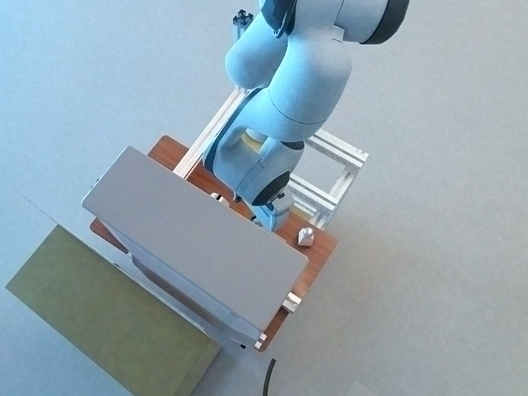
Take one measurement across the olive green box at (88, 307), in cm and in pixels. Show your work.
Physical size ≈ 26.5 cm
Endpoints: (66, 338), (119, 266)
Size in the image = √((119 − 66)² + (338 − 266)²) = 89 px
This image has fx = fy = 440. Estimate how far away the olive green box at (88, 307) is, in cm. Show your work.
Depth = focal length × physical size ÷ size in the image = 440 × 26.5 ÷ 89 = 131.0 cm
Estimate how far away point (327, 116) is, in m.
0.697
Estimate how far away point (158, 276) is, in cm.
109.0
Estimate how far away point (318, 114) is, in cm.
68.0
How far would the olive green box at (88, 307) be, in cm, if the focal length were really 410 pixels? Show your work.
Depth = focal length × physical size ÷ size in the image = 410 × 26.5 ÷ 89 = 122.1 cm
